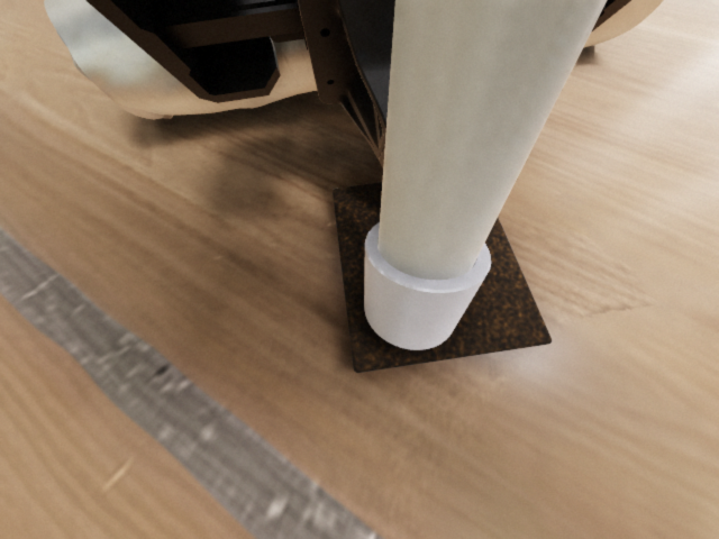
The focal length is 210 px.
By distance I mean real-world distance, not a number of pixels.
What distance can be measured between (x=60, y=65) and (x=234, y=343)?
10.47 inches

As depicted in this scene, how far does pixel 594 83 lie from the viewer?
0.140 metres

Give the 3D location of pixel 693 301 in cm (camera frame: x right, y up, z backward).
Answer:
(14.8, -1.4, -9.5)

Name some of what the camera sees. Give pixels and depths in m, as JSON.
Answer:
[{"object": "white tube", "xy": [439, 194], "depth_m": 0.037}]

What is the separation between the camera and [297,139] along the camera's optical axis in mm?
133

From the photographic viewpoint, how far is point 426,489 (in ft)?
0.254

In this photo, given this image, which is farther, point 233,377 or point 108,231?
point 108,231

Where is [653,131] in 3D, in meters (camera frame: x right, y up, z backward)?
(0.172, 0.080, -0.126)

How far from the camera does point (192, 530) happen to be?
7.6cm

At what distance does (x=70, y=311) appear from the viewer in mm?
103

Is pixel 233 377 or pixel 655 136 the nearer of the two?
pixel 233 377

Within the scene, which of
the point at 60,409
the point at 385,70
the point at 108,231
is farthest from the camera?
the point at 108,231

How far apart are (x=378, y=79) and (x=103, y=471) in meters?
0.174

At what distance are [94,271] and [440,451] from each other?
0.181 meters

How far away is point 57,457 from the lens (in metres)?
0.084

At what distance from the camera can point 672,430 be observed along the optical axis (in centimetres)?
8.1

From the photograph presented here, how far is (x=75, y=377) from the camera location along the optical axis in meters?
0.093

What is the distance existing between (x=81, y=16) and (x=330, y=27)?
0.123 meters
